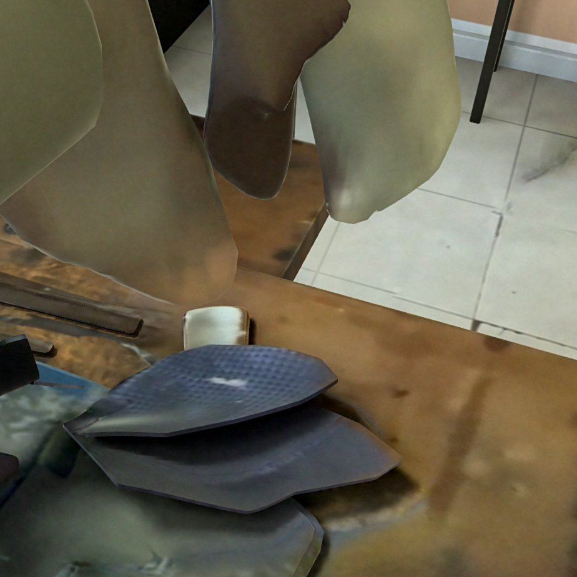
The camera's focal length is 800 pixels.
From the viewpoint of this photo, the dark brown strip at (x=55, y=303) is 12.3 inches away.
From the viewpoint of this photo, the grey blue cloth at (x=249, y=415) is 9.7 inches away.
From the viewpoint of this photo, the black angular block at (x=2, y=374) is 9.0 inches away.
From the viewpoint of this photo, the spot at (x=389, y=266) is 60.1 inches away.
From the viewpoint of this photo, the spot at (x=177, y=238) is 7.2 inches away.
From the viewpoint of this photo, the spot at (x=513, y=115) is 73.3 inches away.
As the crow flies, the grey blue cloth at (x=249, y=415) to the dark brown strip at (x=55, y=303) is 4.2 inches.
